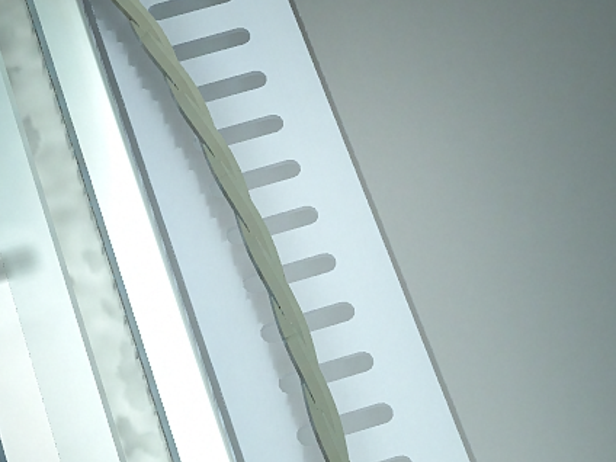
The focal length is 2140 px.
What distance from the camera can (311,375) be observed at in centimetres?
38.4

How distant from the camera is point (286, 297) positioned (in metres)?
0.39

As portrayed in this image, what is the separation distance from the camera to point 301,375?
385mm

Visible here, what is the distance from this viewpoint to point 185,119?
0.41m

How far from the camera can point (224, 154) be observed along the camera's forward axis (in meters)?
0.41

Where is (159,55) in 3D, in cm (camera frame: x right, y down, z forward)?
(-2.9, -3.4, 41.8)

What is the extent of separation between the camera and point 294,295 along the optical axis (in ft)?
1.29

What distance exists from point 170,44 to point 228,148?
0.03 m

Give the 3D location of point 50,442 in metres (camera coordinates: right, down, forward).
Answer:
(-0.047, 0.038, 0.389)

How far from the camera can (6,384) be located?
0.39m

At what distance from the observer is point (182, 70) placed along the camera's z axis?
41.7cm

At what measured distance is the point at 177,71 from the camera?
0.42 m

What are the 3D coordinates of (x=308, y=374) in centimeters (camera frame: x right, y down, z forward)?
(0.0, 2.6, 38.4)
